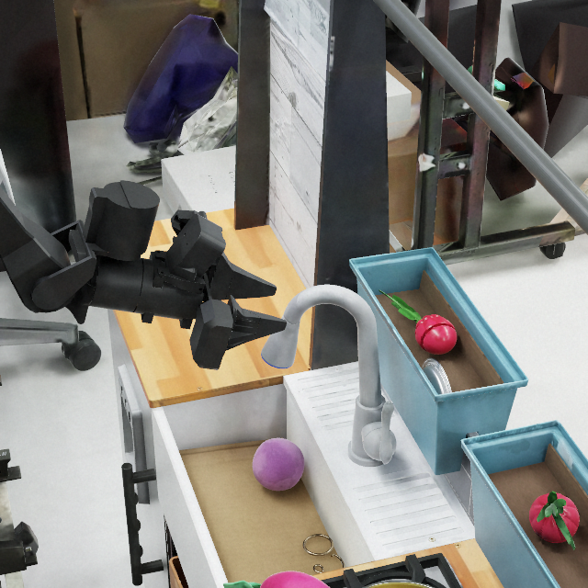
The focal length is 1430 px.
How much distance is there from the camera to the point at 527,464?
138.7 cm

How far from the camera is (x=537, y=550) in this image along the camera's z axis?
1287mm

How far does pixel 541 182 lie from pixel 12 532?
61.3 centimetres

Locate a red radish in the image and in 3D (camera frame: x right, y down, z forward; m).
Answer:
[560,510], at (0.233, 0.189, 1.245)

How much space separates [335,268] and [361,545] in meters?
0.33

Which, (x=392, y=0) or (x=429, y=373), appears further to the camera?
(x=429, y=373)

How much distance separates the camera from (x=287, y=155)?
6.101 feet

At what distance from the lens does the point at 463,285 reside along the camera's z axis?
292.2 centimetres

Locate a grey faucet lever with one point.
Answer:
(374, 443)

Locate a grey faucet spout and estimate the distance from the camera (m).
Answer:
(277,352), 1.516 m

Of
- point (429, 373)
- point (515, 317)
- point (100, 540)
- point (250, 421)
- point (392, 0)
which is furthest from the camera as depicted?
point (515, 317)

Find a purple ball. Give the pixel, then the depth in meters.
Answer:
(271, 466), 1.660 meters

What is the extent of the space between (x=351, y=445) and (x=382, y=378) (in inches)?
3.28

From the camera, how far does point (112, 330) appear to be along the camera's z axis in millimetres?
1983

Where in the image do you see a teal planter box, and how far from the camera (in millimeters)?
(491,536), 1355 millimeters

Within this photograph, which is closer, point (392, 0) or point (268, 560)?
point (392, 0)

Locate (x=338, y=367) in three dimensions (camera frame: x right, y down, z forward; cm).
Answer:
(5.4, 9.0, 172.7)

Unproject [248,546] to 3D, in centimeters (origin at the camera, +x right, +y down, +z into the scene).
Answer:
(-5.1, 28.4, 160.9)

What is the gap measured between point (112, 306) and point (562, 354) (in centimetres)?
146.0

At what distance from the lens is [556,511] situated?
122.6 cm

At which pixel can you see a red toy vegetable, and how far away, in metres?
[434, 325], 1.530 metres

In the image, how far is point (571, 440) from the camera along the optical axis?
135.7 cm

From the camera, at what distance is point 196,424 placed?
5.631 ft
